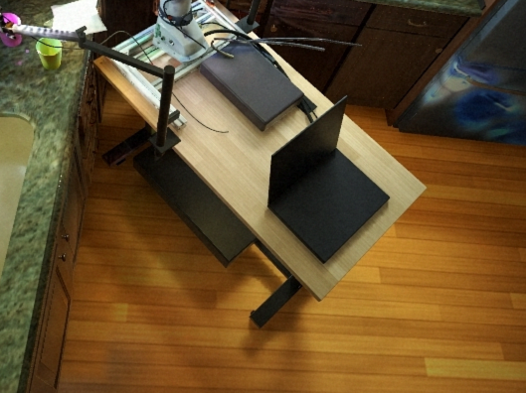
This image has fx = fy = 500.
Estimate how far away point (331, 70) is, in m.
2.572
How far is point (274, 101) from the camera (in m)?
1.809
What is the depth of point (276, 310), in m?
2.211
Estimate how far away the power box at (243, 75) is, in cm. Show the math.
Real size ≈ 33.6 cm
Edges: (221, 53), (285, 115)
Size in the image = √((285 − 221)² + (115 − 53)²) = 89 px
Distance from the camera = focal length × real size / size in the image = 500 × 33.6 / 89 = 188.8 cm
